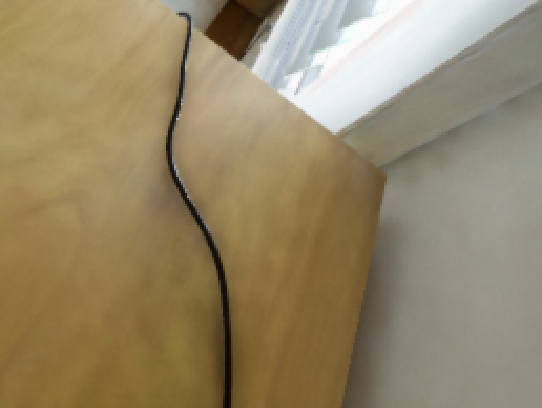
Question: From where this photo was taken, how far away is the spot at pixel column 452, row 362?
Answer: 0.305 m

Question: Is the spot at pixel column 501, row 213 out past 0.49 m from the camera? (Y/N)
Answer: N

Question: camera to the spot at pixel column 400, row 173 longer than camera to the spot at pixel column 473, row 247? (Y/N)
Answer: Y

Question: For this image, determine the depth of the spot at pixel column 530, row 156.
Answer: 0.349 m

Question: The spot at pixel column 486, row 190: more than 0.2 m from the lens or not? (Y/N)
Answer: Y

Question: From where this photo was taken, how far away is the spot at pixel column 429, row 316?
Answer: 0.334 m

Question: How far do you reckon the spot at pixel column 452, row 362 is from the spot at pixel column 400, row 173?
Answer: 0.177 m

